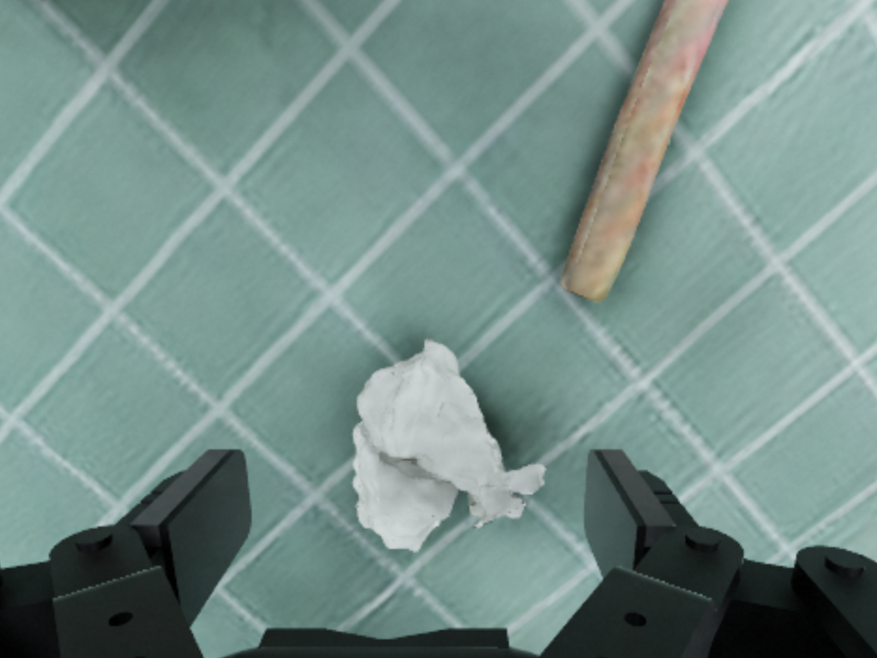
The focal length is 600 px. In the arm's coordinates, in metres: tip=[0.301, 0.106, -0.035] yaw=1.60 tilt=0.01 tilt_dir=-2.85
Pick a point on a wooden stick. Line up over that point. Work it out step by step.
Wooden stick: pixel (603, 226)
Spot straight below the gripper: (420, 465)
Error right in the image ≈ 0.045 m
Error up in the image ≈ 0.058 m
Image right, in the arm's axes = (cos(yaw), sin(yaw)) = (cos(1.60), sin(1.60)) = (-0.029, 1.000)
Image up, in the arm's axes = (-sin(yaw), cos(yaw)) = (-1.000, -0.029)
Move = error right × image right + error up × image up = 0.045 × (-0.029, 1.000) + 0.058 × (-1.000, -0.029) = (-0.059, 0.043) m
New position = tip + move = (0.301, 0.106) + (-0.059, 0.043) = (0.242, 0.149) m
Distance to move = √((-0.059)² + 0.043²) = 0.073 m
Lined up to begin with (within 0.02 m)? 0.073 ≥ 0.02, so no
